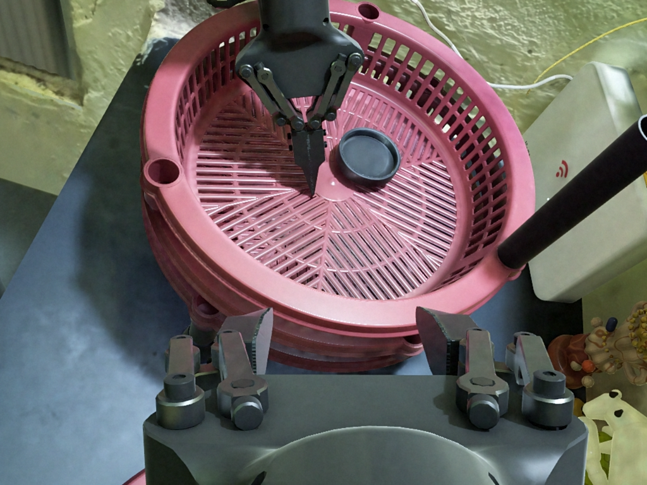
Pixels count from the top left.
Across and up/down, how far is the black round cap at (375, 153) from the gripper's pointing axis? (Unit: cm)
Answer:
Right by 3.7 cm / up by 6.0 cm
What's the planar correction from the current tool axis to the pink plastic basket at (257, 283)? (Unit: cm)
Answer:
Left by 5.0 cm / down by 1.7 cm
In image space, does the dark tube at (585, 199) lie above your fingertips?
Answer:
Yes
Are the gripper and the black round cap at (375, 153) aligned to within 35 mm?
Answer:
No
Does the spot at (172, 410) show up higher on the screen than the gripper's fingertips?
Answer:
No
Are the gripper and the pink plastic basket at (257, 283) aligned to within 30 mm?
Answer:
No
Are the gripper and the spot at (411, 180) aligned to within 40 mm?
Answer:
No
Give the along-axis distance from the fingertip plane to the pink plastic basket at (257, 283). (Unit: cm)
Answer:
12.0 cm
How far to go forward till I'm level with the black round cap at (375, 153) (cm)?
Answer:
27.8 cm
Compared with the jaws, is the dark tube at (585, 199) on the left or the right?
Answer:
Right
